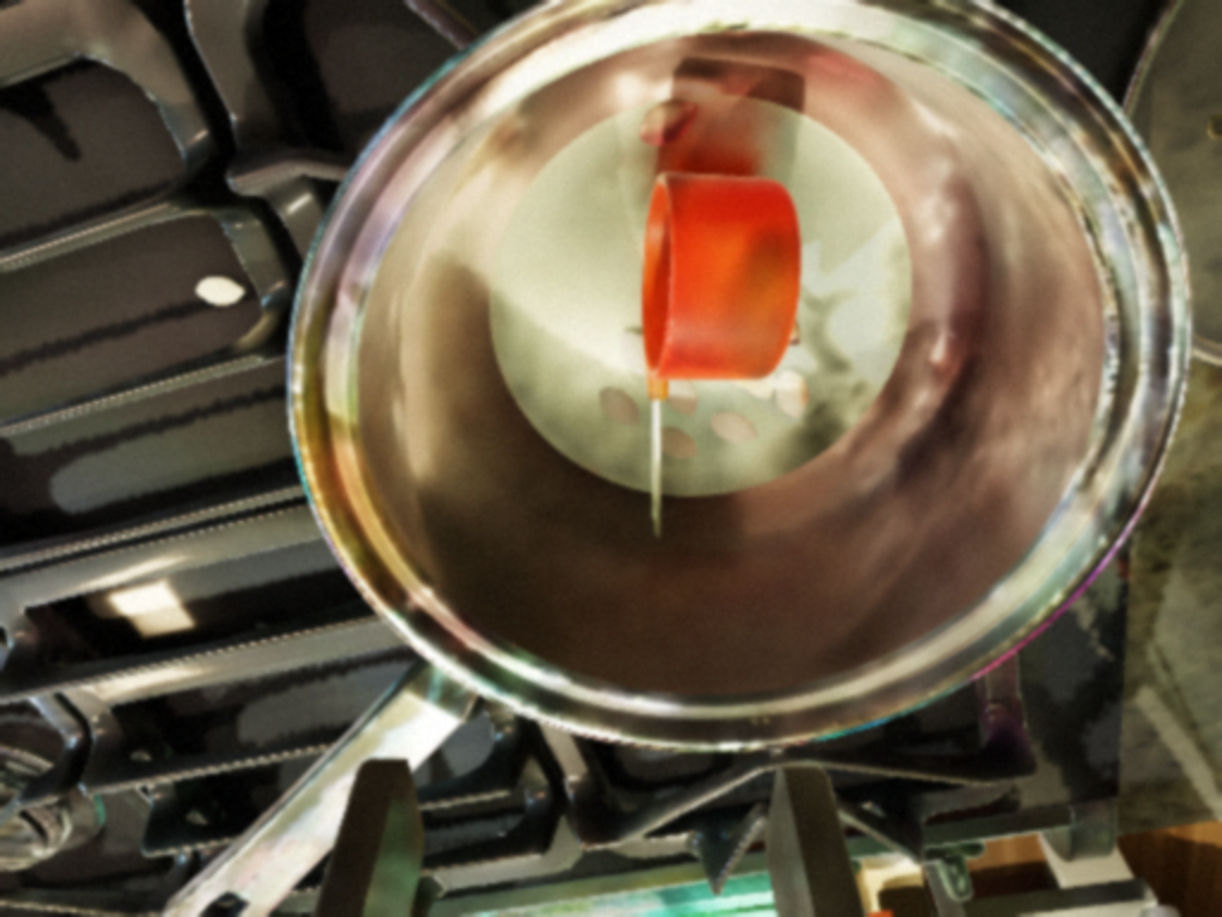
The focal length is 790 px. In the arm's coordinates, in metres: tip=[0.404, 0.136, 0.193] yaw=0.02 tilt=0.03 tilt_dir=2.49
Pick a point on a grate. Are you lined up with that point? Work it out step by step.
Grate: at (118, 748)
Where the gripper would land: (615, 369)
Offset right in the picture ≈ -0.243 m
Offset up in the picture ≈ -0.220 m
Picture right, in the arm's axes = (cos(yaw), sin(yaw)) = (cos(0.02), sin(0.02)) = (1.000, 0.020)
Picture up, in the arm's axes = (-sin(yaw), cos(yaw)) = (-0.020, 1.000)
Move = offset right × picture right + offset up × picture up = -0.243 × (1.000, 0.020) + (-0.220) × (-0.020, 1.000) = (-0.239, -0.225) m
Goal = tip + move = (0.404, 0.136) + (-0.239, -0.225) = (0.165, -0.089) m
Length of the move = √((-0.239)² + (-0.225)²) = 0.328 m
Lined up (within 0.02 m)? 0.328 ≥ 0.02, so no
